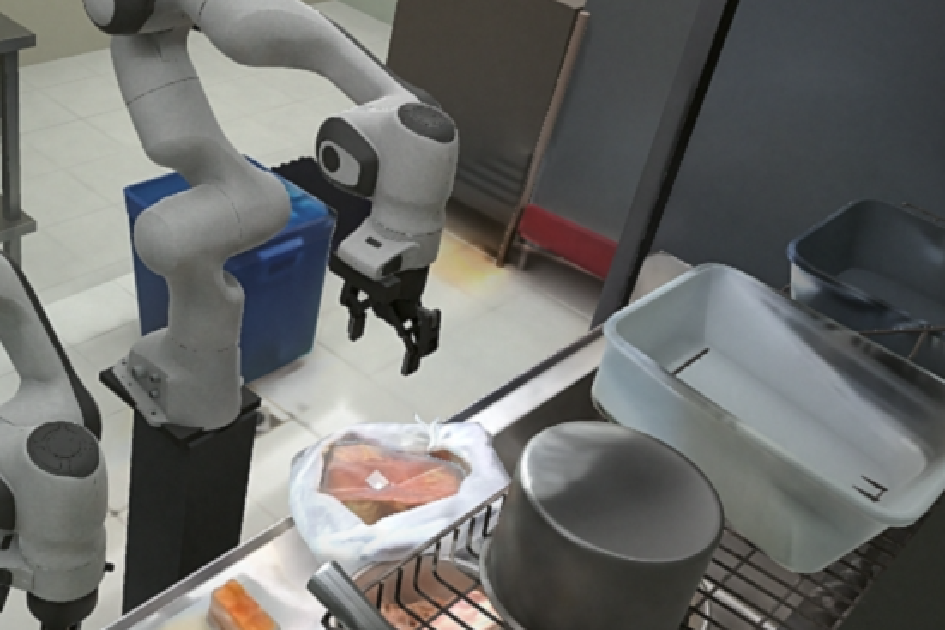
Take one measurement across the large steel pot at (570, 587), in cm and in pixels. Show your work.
Physical size ≈ 17.1 cm
Edges: (502, 509), (699, 582)
Size in the image = sqrt((699 - 502)^2 + (582 - 509)^2) = 210 px
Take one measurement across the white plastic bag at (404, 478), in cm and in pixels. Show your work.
Physical size ≈ 31.5 cm
Edges: (296, 526), (493, 440)
Size in the image = sqrt((493 - 296)^2 + (526 - 440)^2) = 215 px
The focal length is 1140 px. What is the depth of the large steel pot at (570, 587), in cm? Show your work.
Distance from the camera = focal length * physical size / size in the image = 1140 * 17.1 / 210 = 92.8 cm
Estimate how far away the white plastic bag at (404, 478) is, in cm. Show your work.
Distance from the camera = focal length * physical size / size in the image = 1140 * 31.5 / 215 = 167.0 cm
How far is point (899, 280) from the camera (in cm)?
147.6
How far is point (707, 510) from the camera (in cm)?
96.7
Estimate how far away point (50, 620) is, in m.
1.186
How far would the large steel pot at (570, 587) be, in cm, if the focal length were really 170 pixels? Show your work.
Distance from the camera = focal length * physical size / size in the image = 170 * 17.1 / 210 = 13.8 cm
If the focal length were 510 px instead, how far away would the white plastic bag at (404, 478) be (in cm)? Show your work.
Distance from the camera = focal length * physical size / size in the image = 510 * 31.5 / 215 = 74.7 cm
